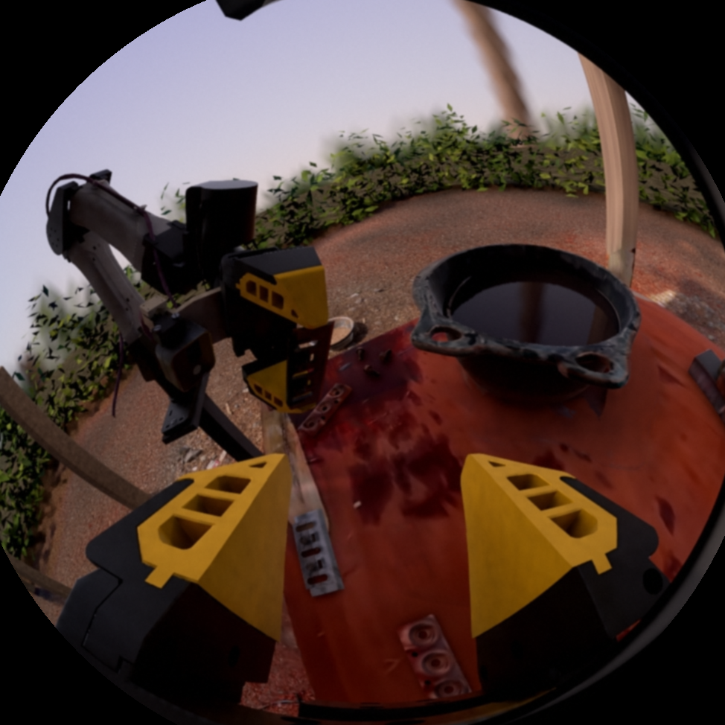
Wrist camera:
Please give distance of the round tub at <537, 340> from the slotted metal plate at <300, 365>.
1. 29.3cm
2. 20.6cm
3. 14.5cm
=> 2. 20.6cm
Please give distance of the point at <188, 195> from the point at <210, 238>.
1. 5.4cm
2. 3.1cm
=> 1. 5.4cm
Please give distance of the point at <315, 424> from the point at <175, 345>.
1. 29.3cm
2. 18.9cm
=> 2. 18.9cm
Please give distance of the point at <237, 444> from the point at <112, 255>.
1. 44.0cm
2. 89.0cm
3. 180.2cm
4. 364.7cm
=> 1. 44.0cm
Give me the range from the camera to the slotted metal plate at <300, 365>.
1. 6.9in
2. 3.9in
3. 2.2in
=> 1. 6.9in
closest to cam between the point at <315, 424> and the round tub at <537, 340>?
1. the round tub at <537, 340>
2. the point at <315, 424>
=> 1. the round tub at <537, 340>
